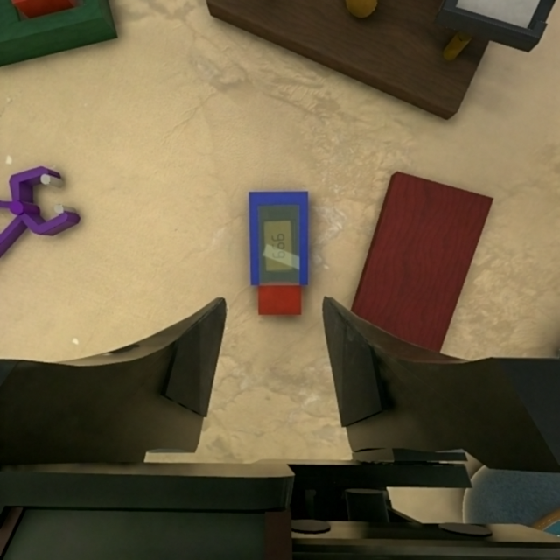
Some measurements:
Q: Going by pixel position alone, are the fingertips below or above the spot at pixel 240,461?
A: Above
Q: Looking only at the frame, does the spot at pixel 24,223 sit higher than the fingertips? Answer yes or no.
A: Yes
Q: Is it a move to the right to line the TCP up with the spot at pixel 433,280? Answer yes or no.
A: Yes
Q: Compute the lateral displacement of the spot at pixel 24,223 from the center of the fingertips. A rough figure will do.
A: 22cm to the left
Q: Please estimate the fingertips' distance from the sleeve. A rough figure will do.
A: Approx. 5cm
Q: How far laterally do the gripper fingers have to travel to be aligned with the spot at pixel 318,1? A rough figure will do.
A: 3cm to the right
